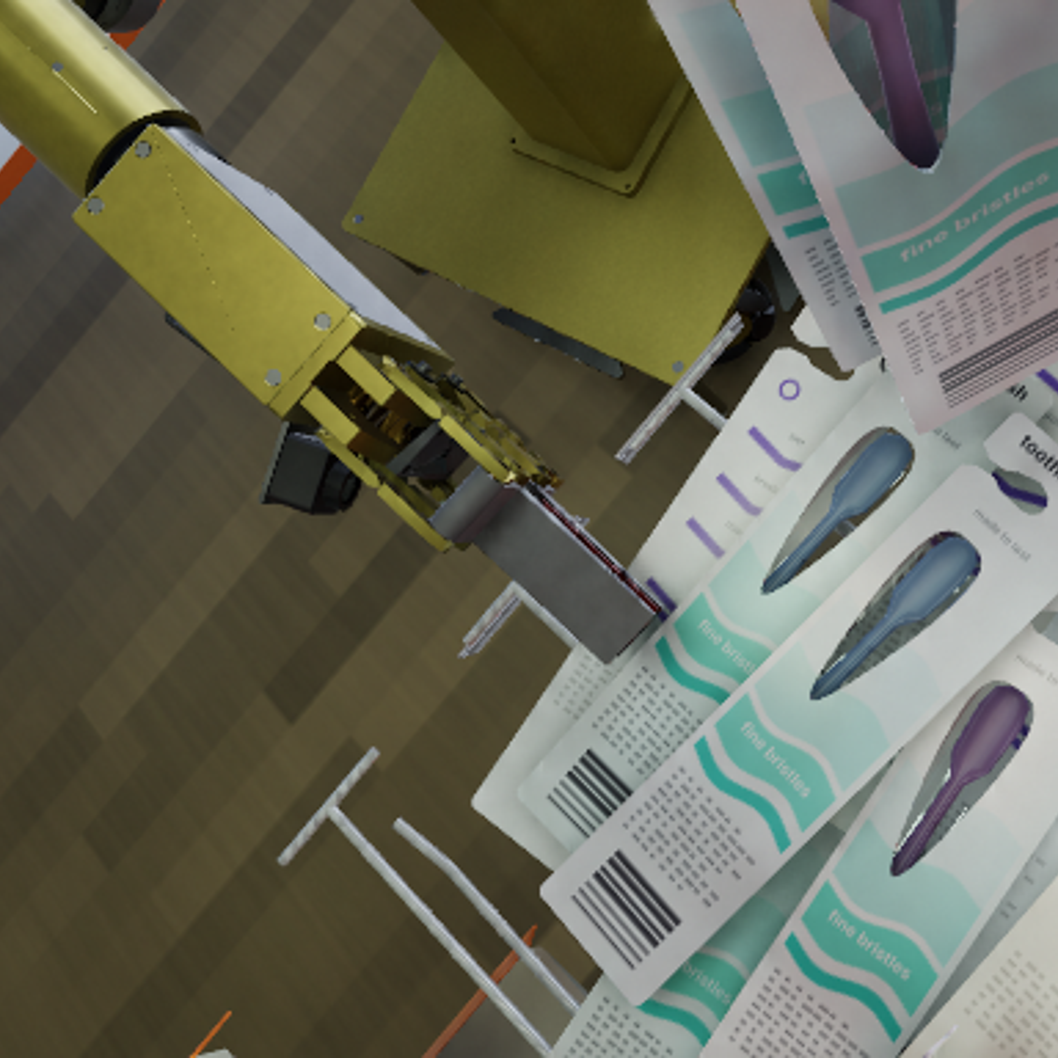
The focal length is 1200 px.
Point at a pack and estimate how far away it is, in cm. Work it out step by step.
Pixel: (929, 896)
Endpoints: (869, 799), (1005, 889)
Apparent size = sqrt((1005 - 869)^2 + (889 - 799)^2) = 163 px
Real size ≈ 5.1 cm
Distance = focal length * real size / apparent size = 1200 * 5.1 / 163 = 37.5 cm
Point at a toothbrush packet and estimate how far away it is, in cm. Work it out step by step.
Pixel: (894, 654)
Endpoints: (774, 650), (887, 763)
Apparent size = sqrt((887 - 774)^2 + (763 - 650)^2) = 160 px
Real size ≈ 5.2 cm
Distance = focal length * real size / apparent size = 1200 * 5.2 / 160 = 39.0 cm
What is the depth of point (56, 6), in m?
0.41
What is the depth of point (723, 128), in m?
0.22
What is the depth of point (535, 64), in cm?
110.1
